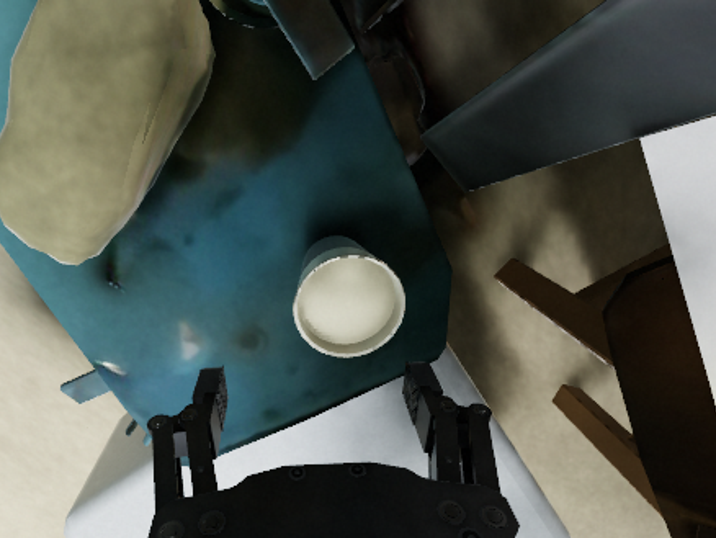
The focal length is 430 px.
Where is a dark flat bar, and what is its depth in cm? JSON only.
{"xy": [317, 40], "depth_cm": 21.9}
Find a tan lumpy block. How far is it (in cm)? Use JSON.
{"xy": [116, 66], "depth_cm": 18.9}
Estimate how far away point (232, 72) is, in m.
0.256
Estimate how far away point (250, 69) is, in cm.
25.6
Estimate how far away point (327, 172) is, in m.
0.281
